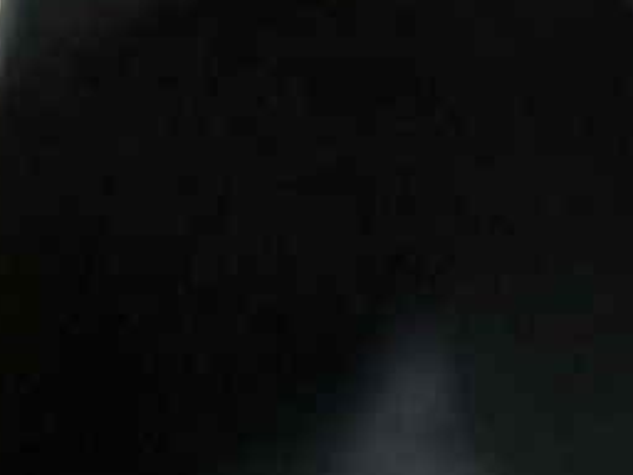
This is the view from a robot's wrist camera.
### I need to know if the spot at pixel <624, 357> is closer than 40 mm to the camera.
yes

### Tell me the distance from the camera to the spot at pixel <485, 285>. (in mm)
30 mm

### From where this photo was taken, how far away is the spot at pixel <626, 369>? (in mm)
27 mm

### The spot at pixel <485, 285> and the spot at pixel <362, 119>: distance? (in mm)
14 mm

